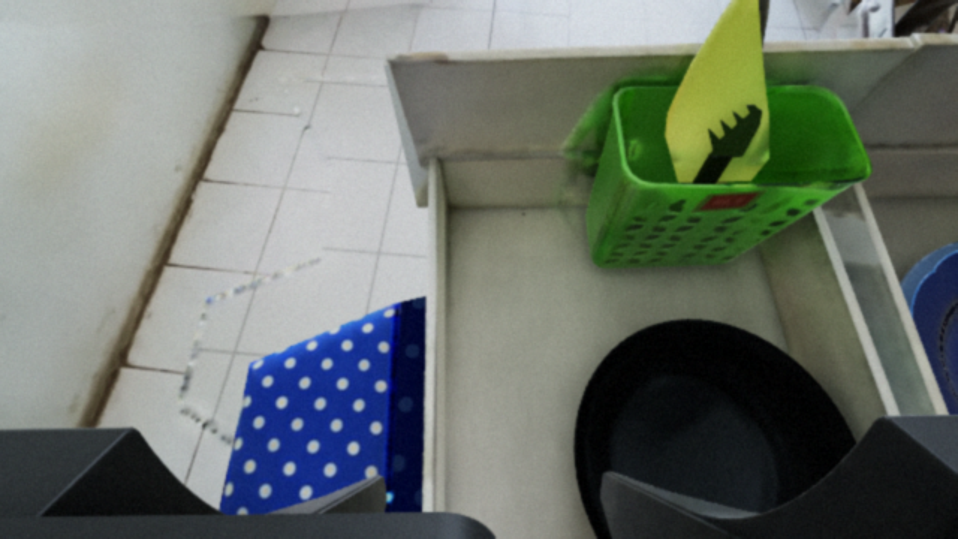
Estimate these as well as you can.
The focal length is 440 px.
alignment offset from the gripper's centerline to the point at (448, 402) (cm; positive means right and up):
-3.1, -12.8
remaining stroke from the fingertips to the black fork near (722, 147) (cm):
23.5
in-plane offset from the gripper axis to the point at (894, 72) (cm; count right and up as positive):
29.7, 12.4
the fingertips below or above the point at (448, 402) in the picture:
below
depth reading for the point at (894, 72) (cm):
32.0
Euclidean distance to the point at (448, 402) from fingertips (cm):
22.7
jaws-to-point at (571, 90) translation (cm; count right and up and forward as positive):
6.3, 11.2, 24.5
